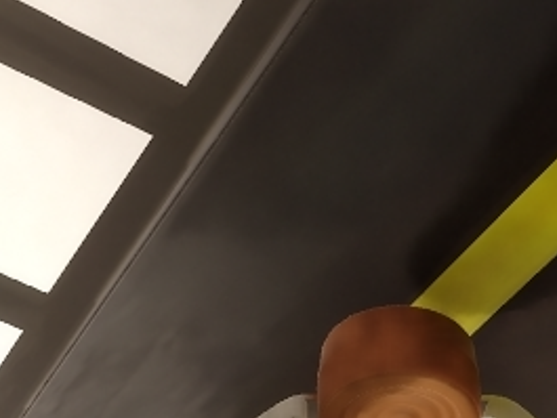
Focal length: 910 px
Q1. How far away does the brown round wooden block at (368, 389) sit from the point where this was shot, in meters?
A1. 0.166 meters

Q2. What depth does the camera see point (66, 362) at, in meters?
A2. 0.224 meters

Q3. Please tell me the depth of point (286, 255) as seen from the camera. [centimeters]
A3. 19.7 centimeters

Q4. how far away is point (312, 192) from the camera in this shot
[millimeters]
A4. 187 millimeters

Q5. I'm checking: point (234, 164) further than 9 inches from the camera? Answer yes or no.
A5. No

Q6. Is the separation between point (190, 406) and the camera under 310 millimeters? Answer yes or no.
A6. Yes

